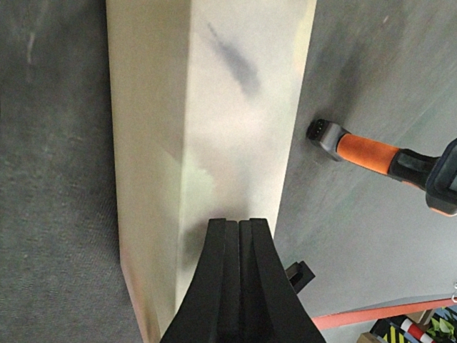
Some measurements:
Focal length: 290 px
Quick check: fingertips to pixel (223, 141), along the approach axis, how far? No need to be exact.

2 centimetres

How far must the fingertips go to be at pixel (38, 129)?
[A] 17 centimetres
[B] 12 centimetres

A

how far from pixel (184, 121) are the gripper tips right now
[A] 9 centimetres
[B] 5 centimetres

B

